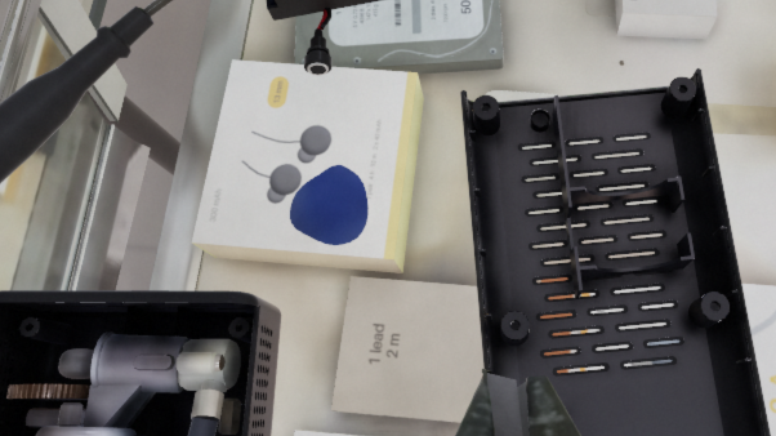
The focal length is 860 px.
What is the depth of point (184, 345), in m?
0.264
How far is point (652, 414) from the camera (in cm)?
27.6
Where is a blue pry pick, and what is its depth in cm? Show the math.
Position in the image: (334, 214)
Edge pixels: (315, 239), (350, 169)
Span in the image = sqrt((350 - 315)^2 + (239 - 169)^2) = 78 px
True span: about 2.7 cm
Depth = focal length * true span / span in the image = 860 * 2.7 / 78 = 29.8 cm
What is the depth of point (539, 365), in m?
0.282
